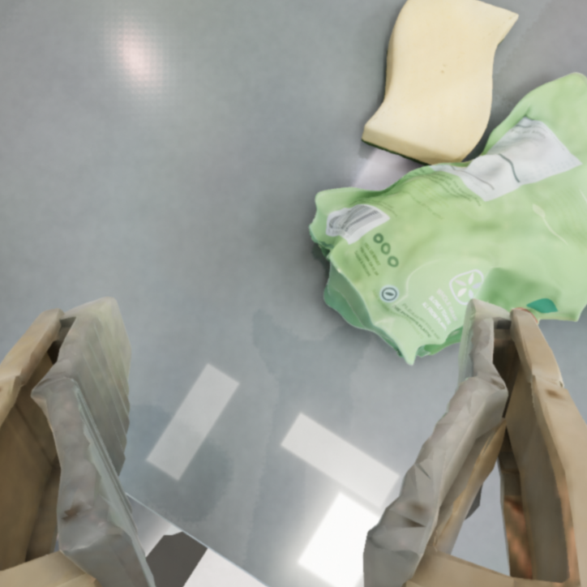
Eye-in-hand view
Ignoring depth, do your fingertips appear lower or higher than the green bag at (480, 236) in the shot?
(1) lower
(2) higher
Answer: (1)
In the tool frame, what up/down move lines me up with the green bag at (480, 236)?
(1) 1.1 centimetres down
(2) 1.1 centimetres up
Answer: (1)
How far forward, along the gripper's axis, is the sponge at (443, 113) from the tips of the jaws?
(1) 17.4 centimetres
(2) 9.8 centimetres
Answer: (1)
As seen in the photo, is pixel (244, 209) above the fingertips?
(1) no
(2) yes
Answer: (2)
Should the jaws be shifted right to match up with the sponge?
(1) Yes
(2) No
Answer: (1)
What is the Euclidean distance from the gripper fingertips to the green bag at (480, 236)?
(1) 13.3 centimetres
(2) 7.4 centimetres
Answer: (1)
